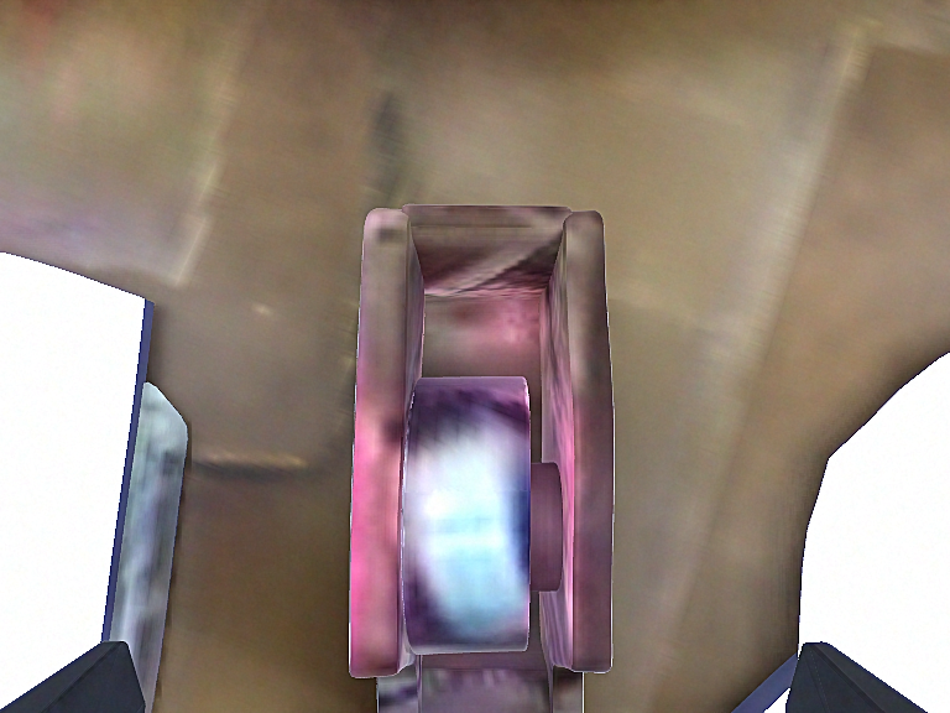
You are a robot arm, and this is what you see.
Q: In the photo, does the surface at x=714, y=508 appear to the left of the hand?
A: no
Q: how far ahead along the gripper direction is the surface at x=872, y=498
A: 8.5 centimeters
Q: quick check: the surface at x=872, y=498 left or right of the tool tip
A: right
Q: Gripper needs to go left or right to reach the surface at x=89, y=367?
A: left
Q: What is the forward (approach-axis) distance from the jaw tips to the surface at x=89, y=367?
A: 11.1 centimeters
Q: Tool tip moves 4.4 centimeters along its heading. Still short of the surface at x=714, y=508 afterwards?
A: yes
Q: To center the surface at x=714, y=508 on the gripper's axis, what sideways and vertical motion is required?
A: right 7.2 centimeters, then down 4.5 centimeters
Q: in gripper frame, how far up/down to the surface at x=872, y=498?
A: down 3.4 centimeters
